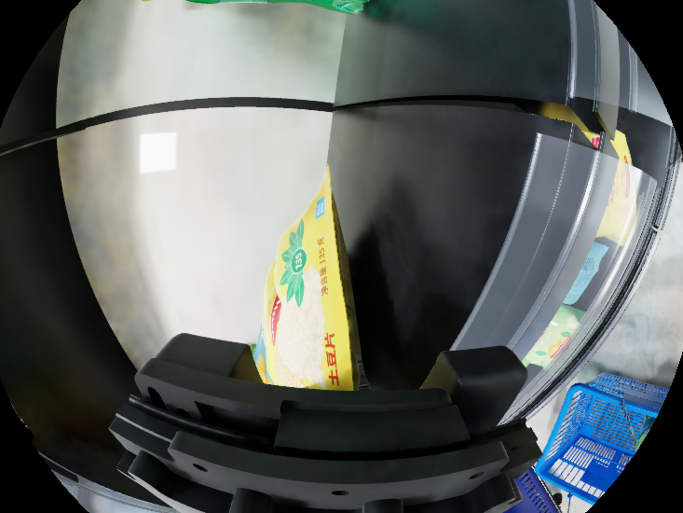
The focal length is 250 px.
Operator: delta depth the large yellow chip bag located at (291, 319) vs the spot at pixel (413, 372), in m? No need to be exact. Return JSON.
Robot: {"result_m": 0.03}
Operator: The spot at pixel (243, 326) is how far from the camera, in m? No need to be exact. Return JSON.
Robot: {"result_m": 0.40}
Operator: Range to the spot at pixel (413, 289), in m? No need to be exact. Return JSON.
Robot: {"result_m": 0.14}
